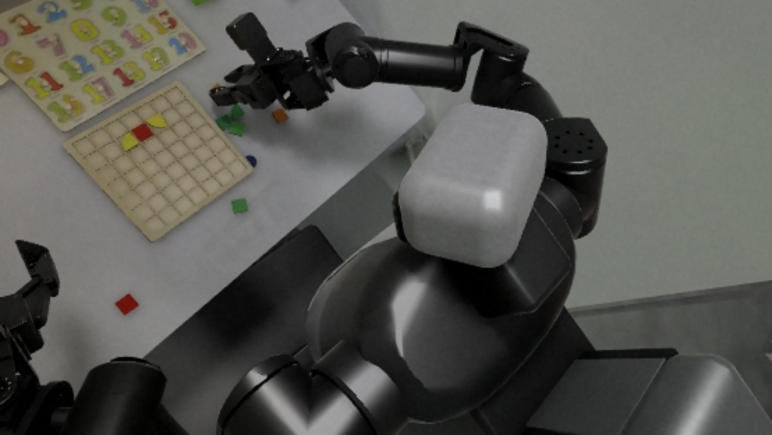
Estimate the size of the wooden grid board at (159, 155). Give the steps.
True span ≈ 22.9 cm
Edges: (110, 197), (207, 115)
Span in the image = √((207 - 110)² + (197 - 115)²) = 127 px
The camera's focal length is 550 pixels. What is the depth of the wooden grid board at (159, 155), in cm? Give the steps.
Depth = focal length × true span / span in the image = 550 × 22.9 / 127 = 99.2 cm
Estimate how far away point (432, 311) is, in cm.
52.9
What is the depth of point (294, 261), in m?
1.545
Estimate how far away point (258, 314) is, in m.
1.459
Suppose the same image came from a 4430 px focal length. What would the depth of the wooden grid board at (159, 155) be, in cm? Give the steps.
Depth = focal length × true span / span in the image = 4430 × 22.9 / 127 = 798.8 cm
